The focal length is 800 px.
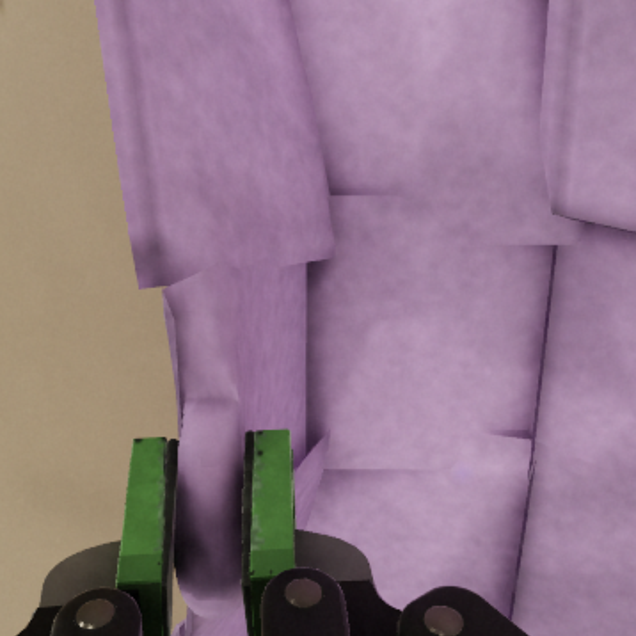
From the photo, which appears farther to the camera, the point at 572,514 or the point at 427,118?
the point at 572,514

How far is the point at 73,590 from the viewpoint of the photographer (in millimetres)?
122

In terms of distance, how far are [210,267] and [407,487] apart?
120 millimetres

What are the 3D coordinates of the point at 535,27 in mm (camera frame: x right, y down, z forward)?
(56, -75, 203)

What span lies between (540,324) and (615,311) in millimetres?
21

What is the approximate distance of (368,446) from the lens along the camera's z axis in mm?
241

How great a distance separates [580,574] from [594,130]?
13.1 cm

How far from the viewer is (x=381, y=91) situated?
213mm

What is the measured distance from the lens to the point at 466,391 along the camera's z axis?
237mm

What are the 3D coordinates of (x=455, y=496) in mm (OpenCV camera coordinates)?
(42, 54, 251)

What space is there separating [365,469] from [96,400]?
0.15m

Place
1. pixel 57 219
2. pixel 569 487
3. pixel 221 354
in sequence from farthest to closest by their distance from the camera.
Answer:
pixel 57 219
pixel 569 487
pixel 221 354

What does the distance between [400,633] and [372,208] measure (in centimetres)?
13.2

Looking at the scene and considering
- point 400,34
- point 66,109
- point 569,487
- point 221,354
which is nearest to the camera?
point 221,354

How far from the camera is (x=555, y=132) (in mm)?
208

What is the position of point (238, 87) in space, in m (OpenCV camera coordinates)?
(-0.019, -0.055, 0.187)

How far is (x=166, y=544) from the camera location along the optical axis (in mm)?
126

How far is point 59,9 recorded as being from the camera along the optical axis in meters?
0.27

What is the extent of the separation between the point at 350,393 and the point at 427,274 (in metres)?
0.04

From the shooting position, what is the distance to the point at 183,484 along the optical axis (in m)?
0.14

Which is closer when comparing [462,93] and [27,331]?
[462,93]

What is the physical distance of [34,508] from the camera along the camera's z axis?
403 millimetres

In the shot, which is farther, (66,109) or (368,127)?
(66,109)
